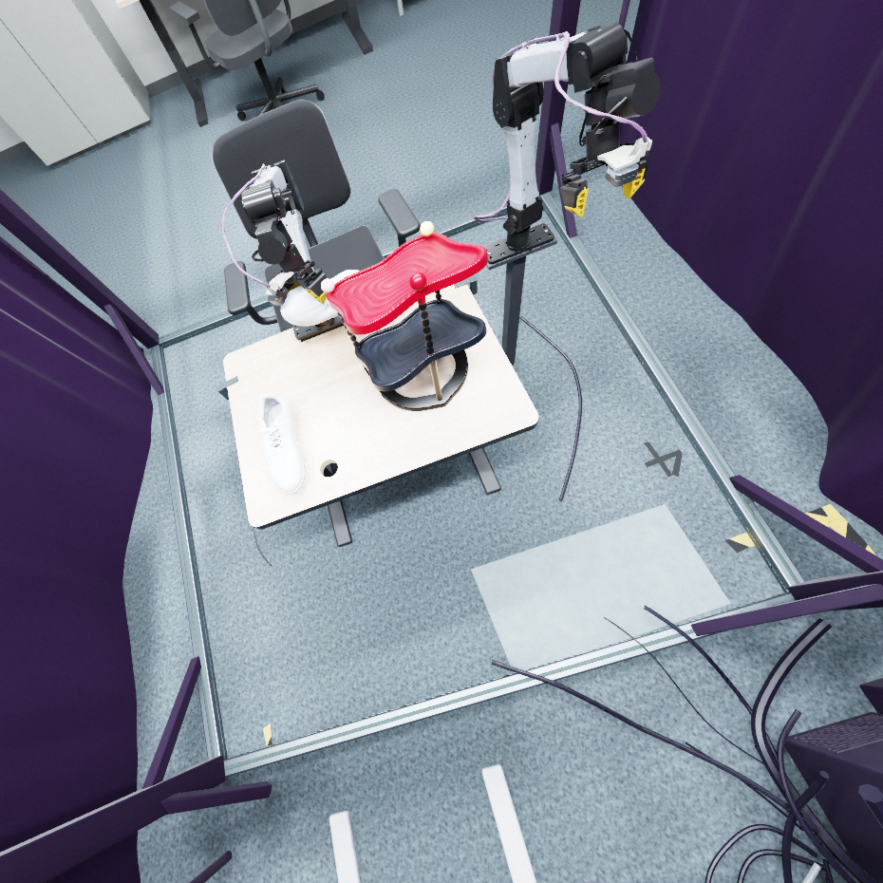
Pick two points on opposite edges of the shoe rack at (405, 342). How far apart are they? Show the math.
Actual span ≈ 37.2 cm
Opposite edges: (392, 252), (465, 379)
Span in pixels = sqrt((465 - 392)^2 + (379 - 252)^2) = 146 px
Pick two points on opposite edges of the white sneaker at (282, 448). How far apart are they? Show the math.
Actual span ≈ 27.9 cm
Opposite edges: (271, 393), (292, 494)
Span in pixels = sqrt((292 - 271)^2 + (494 - 393)^2) = 103 px
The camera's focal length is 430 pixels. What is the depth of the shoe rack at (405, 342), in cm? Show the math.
Depth = focal length * actual span / span in pixels = 430 * 37.2 / 146 = 109.6 cm
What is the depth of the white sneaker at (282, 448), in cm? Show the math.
Depth = focal length * actual span / span in pixels = 430 * 27.9 / 103 = 116.5 cm
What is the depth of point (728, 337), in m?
1.65
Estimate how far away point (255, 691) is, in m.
1.51
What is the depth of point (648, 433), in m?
1.57
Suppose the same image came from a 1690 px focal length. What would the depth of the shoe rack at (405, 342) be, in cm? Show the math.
Depth = focal length * actual span / span in pixels = 1690 * 37.2 / 146 = 430.6 cm
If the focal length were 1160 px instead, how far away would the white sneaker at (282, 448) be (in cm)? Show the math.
Depth = focal length * actual span / span in pixels = 1160 * 27.9 / 103 = 314.2 cm
